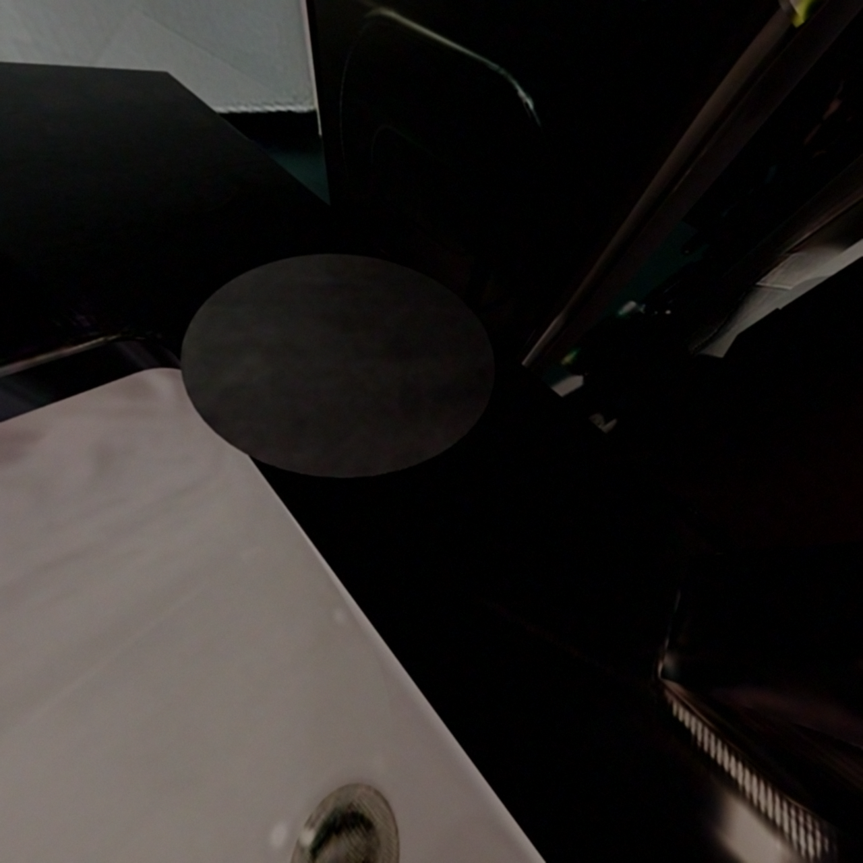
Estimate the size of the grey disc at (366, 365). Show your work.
Actual span: about 7.3 cm
Edge pixels: (180, 365), (495, 365)
Span in pixels = 495 - 180 = 315 px
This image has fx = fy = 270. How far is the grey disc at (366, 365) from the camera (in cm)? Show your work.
Distance = focal length * actual span / span in pixels = 270 * 7.3 / 315 = 6.3 cm
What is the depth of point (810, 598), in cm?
6.2
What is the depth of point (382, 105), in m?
0.34
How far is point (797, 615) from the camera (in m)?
0.06
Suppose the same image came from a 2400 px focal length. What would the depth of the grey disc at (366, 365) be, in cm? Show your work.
Distance = focal length * actual span / span in pixels = 2400 * 7.3 / 315 = 55.6 cm
